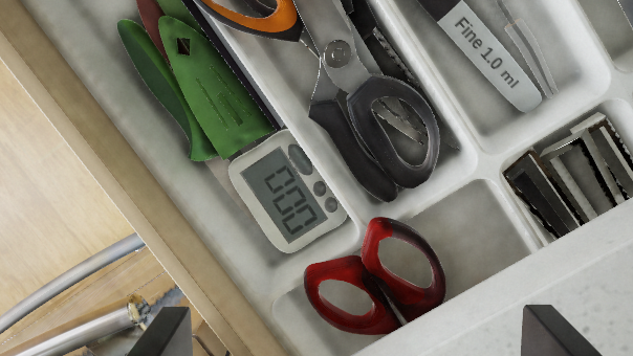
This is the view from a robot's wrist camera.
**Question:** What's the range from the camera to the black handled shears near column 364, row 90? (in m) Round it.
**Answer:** around 0.41 metres

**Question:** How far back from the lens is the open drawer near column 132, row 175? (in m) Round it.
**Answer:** around 0.40 metres

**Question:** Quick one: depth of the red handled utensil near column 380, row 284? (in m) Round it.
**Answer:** around 0.43 metres

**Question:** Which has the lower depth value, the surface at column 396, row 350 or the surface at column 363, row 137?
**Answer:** the surface at column 396, row 350

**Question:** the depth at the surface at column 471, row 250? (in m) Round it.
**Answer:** around 0.47 metres

